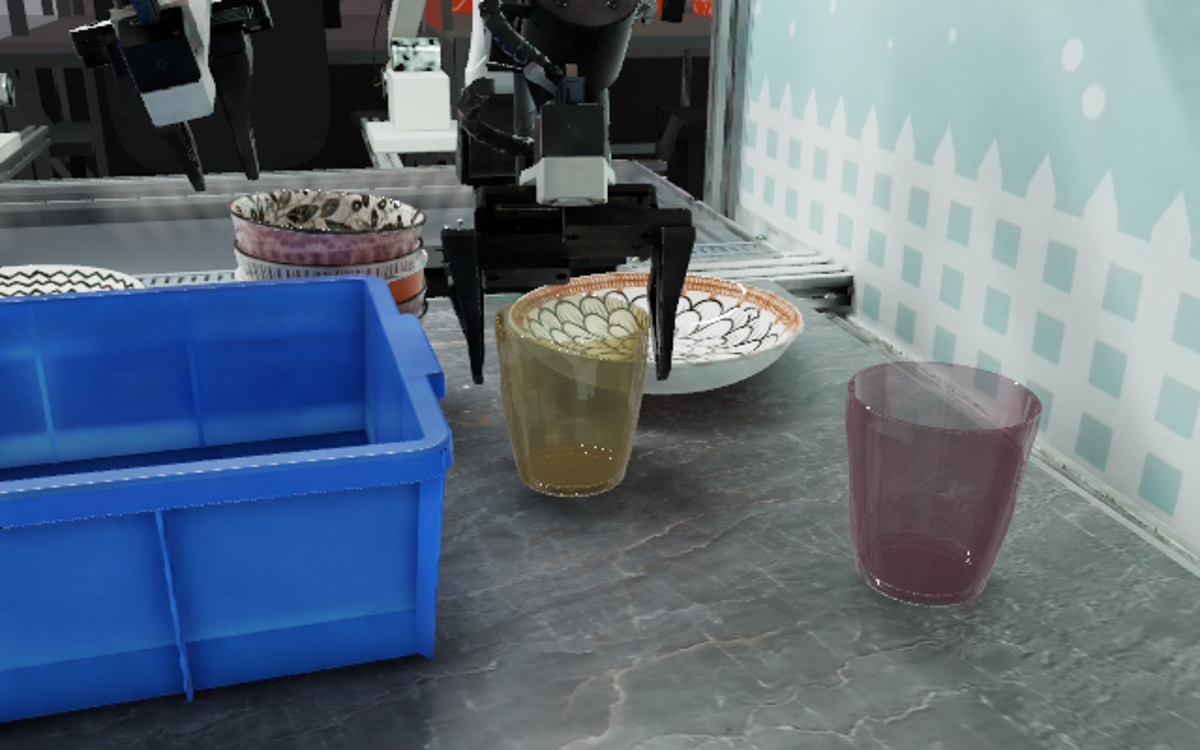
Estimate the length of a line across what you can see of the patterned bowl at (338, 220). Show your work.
Actual span ≈ 10.8 cm
Edges: (234, 226), (421, 226)
Span in pixels = 421 - 234 = 187 px
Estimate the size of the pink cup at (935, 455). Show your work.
Actual span ≈ 11.5 cm
Edges: (915, 605), (949, 363)
Span in pixels = √((949 - 915)² + (605 - 363)²) = 244 px
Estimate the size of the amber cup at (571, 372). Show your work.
Actual span ≈ 11.5 cm
Edges: (571, 294), (571, 496)
Span in pixels = 496 - 294 = 202 px
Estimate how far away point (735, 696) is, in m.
0.43
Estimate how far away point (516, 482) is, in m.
0.60
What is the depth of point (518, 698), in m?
0.43
